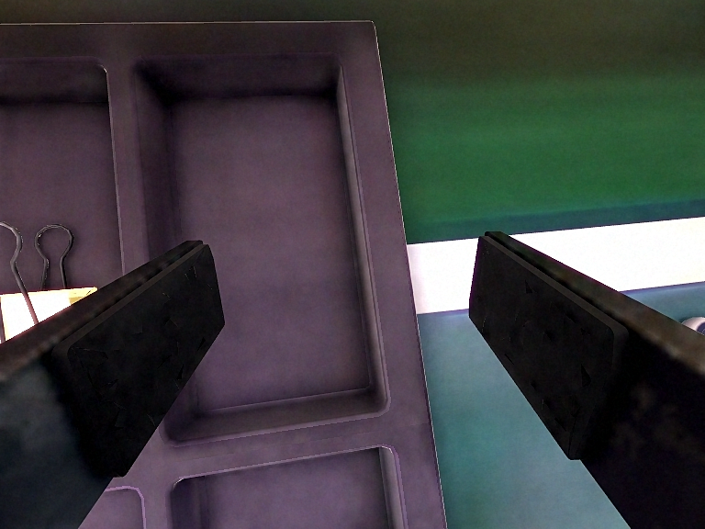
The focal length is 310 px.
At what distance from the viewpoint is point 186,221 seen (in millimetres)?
161

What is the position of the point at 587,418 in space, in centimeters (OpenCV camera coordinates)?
(3.4, 2.2, 4.4)

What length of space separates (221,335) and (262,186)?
0.080 m

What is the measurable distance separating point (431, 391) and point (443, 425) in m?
0.019

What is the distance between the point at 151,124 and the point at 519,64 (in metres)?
0.234

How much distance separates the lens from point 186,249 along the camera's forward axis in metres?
0.072

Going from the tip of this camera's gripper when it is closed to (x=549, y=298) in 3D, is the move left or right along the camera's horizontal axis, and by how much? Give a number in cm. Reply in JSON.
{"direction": "right", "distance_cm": 3.5}

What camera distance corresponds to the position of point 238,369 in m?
0.158

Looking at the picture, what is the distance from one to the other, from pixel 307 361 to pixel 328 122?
0.130m

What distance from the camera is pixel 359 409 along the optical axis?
144 millimetres

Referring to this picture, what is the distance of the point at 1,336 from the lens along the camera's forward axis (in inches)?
5.22

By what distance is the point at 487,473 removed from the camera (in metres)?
0.170

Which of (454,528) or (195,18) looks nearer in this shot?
(454,528)

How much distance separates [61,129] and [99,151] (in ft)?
0.071

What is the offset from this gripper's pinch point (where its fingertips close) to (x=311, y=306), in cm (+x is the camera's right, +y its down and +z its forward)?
(-2.0, 1.7, 8.1)

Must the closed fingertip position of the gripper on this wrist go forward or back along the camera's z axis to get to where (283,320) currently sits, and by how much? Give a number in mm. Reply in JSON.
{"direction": "forward", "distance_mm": 79}

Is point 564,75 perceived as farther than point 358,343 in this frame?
Yes

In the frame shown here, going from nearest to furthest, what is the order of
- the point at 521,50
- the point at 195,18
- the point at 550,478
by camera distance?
the point at 550,478 → the point at 195,18 → the point at 521,50

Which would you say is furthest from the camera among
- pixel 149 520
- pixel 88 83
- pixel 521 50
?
pixel 521 50

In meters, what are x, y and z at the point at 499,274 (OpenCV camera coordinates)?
(0.033, 0.002, 0.069)

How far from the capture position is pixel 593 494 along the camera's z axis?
0.574 feet

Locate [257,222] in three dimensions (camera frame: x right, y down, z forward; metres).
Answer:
(-0.050, -0.022, 0.164)

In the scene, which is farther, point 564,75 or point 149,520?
point 564,75

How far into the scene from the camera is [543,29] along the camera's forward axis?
0.723 feet

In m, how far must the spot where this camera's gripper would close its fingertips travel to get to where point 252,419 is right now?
0.101

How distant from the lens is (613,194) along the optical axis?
0.217 m

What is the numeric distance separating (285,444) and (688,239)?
0.260 meters
